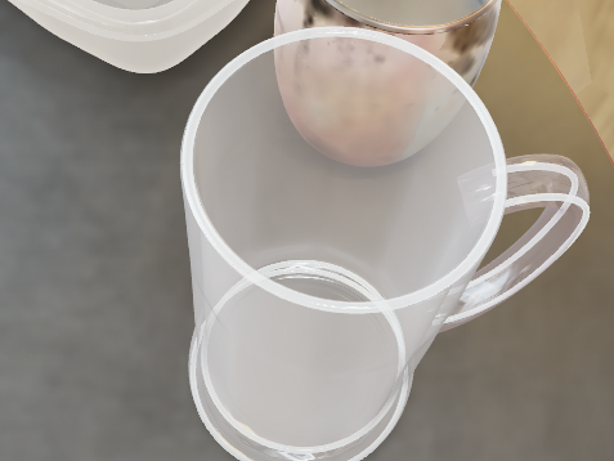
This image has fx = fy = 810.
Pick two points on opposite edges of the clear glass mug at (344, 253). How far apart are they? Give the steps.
Real size ≈ 9.0 cm
Opposite edges: (193, 107), (433, 338)
Apparent size = √((433 − 193)² + (338 − 107)²) = 333 px
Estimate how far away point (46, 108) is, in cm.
40.2
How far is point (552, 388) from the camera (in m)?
0.365
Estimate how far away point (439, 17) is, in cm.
39.9
